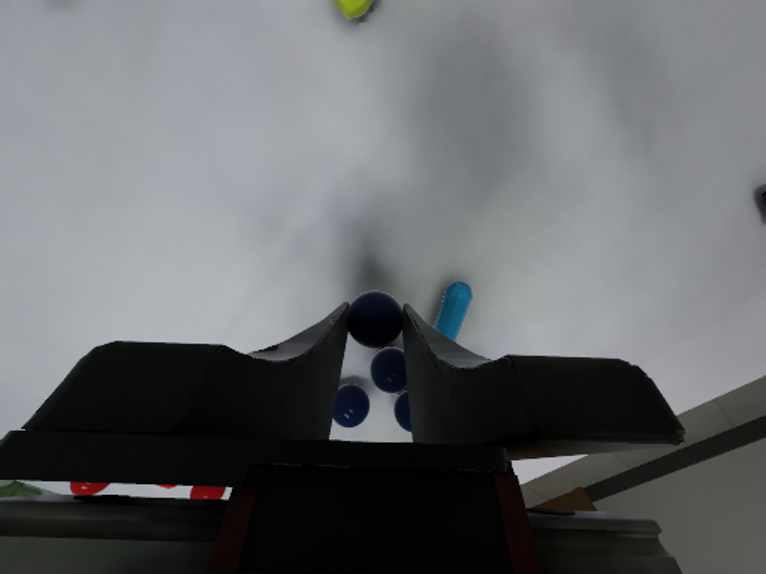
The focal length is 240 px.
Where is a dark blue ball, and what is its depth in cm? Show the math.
Position in the image: (368, 308)
Edge pixels: (375, 289), (375, 348)
Apparent span = 348 - 289 = 59 px
Physical span ≈ 3.2 cm
Distance from the camera = focal length · physical span / apparent span = 240 · 3.2 / 59 = 13.0 cm
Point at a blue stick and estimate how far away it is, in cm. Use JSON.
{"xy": [458, 293], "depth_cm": 15.8}
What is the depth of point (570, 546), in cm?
2.8
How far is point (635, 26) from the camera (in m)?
0.11
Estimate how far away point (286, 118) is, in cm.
12.8
